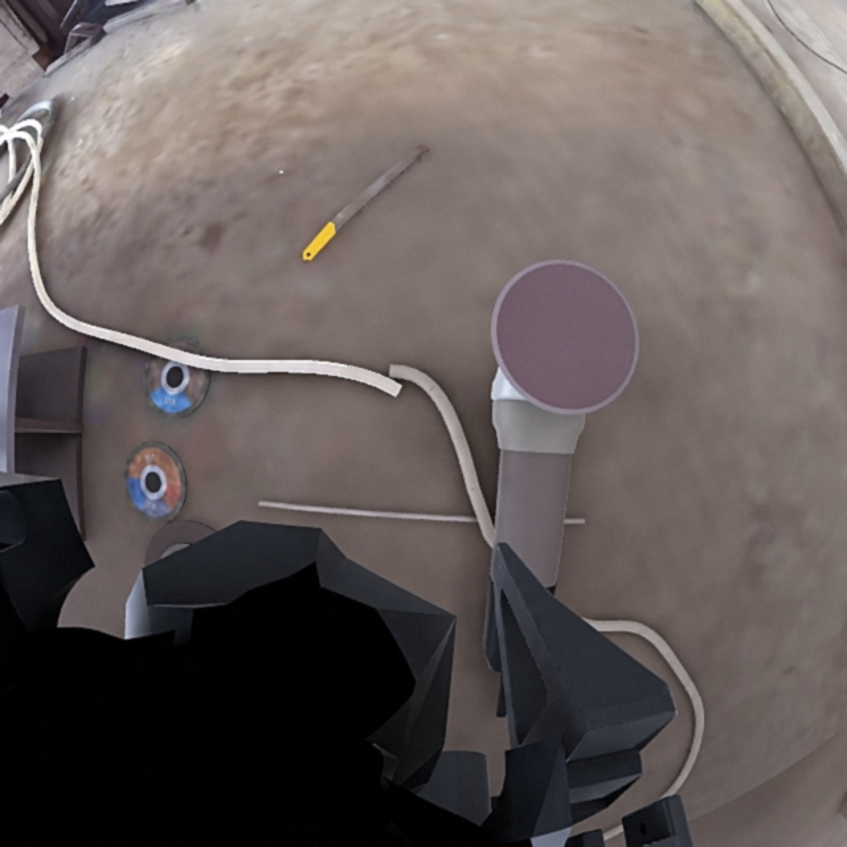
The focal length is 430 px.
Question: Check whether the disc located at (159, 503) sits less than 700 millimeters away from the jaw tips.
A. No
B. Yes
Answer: B.

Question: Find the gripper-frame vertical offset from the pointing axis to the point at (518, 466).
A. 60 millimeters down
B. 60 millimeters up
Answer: A.

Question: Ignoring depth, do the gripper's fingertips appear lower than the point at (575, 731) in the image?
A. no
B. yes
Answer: A.

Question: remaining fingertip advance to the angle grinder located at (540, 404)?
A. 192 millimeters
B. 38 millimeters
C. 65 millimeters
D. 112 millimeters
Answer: D.

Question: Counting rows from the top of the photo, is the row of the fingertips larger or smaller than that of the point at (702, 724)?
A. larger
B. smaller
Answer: B.

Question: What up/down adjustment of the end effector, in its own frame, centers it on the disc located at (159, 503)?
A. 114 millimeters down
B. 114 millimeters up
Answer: A.

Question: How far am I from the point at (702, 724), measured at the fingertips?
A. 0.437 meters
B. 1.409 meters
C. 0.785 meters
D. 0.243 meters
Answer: A.

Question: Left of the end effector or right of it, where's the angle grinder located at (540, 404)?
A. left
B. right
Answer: B.

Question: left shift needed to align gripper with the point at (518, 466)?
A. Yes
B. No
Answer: B.

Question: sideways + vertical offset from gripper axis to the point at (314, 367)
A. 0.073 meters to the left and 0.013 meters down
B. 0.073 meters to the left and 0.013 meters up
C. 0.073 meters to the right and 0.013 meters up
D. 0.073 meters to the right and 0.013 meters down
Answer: A.

